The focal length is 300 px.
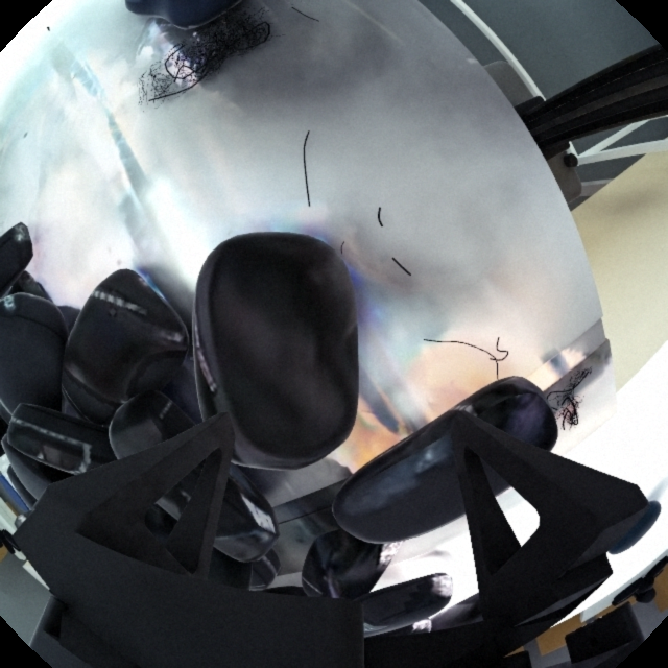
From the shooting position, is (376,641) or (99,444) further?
(99,444)

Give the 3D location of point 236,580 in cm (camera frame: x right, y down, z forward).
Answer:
(-6.1, 15.4, 13.6)

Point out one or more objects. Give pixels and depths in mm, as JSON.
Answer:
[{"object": "black case", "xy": [255, 314], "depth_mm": 120}, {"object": "black thread scrap", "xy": [571, 418], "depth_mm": 161}]

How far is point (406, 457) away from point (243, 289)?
116mm

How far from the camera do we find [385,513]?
0.523 ft

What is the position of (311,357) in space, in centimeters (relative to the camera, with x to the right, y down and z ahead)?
(-1.0, 1.0, 12.9)

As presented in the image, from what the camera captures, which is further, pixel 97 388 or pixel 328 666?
pixel 97 388

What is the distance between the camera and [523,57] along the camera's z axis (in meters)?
0.603

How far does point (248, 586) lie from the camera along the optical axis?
14.2cm

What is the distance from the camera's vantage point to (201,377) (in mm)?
132

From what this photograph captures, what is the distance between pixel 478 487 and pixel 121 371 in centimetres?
18.1

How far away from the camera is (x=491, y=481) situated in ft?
0.478

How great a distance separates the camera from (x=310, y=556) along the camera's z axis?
0.215 m

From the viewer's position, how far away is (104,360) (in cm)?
13.7

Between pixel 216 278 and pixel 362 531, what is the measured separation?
17.7 cm

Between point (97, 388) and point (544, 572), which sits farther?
point (97, 388)

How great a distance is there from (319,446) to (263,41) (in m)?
0.226

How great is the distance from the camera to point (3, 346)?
4.29 inches
